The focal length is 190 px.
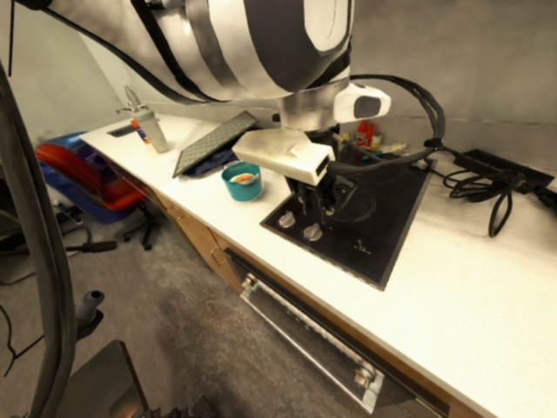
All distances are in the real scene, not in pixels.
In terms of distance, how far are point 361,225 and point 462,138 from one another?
438 mm

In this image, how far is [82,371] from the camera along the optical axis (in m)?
0.418

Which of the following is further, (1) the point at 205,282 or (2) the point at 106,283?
(2) the point at 106,283

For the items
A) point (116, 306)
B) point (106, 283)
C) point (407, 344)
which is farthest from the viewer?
point (106, 283)

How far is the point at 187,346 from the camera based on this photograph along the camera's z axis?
1090mm

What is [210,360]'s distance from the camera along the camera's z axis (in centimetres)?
102.4

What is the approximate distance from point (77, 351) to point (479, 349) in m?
1.896

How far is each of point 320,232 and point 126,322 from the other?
60.73 inches

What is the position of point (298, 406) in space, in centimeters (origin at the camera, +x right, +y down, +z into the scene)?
(8.8, 88.7, 84.6)

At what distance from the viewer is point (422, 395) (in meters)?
0.320

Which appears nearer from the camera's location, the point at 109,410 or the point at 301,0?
the point at 301,0

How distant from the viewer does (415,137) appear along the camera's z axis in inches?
24.32

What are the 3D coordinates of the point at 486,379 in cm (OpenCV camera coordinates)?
(25.6, 20.9, 23.1)

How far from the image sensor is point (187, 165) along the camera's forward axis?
2.372 ft

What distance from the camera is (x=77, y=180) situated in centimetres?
124.4

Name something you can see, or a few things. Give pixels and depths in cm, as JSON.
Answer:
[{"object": "chair", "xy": [91, 187], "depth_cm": 128.9}, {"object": "grey shaker bottle", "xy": [163, 145], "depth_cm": 96.9}, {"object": "teal pot", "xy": [245, 191], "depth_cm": 53.2}]

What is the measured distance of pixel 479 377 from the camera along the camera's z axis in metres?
0.233

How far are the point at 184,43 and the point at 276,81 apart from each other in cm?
7.0
